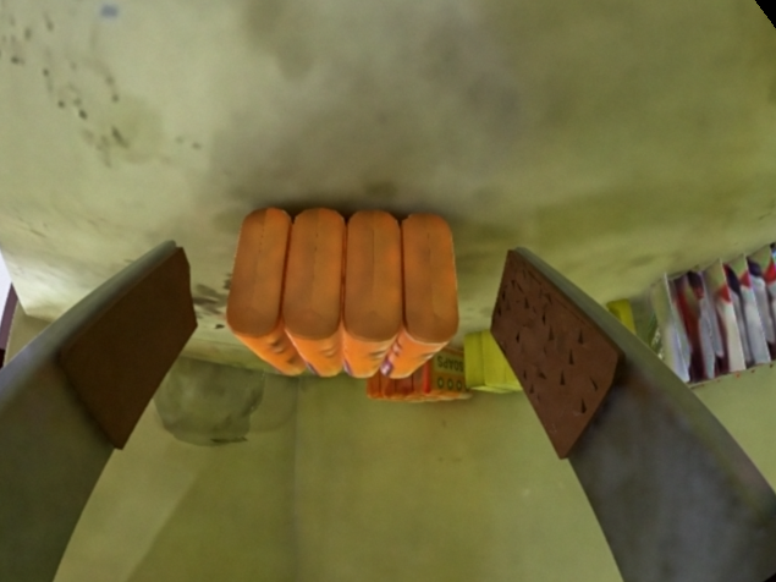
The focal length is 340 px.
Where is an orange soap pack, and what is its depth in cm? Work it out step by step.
Pixel: (409, 285)
Edges: (229, 289), (458, 296)
Size in the image = √((458 − 229)² + (296 − 289)²) = 229 px
Real size ≈ 6.2 cm
Distance from the camera = focal length × real size / size in the image = 340 × 6.2 / 229 = 9.2 cm
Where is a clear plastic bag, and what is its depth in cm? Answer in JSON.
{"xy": [192, 389], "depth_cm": 31.1}
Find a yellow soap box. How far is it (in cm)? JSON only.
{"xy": [479, 382], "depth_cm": 21.2}
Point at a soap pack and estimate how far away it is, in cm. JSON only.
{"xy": [750, 268], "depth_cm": 9.3}
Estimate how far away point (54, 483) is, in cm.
3.3
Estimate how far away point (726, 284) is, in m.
0.101
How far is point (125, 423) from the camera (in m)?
0.053
